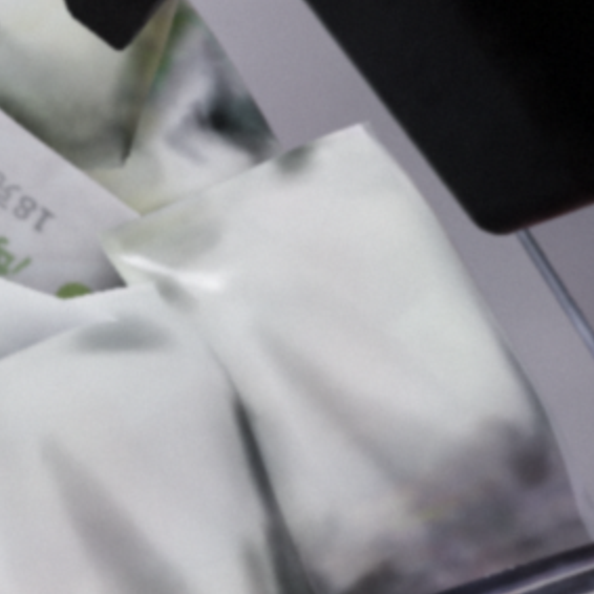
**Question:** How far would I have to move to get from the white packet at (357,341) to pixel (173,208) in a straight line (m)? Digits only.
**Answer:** 0.059

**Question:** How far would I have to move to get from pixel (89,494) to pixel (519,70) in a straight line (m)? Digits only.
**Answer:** 0.154

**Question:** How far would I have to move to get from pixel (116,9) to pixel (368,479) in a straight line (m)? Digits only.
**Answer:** 0.106

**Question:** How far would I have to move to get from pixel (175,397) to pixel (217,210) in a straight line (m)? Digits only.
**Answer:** 0.058

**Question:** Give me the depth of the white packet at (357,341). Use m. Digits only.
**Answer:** 0.271

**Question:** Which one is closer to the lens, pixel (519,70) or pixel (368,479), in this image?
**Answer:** pixel (519,70)

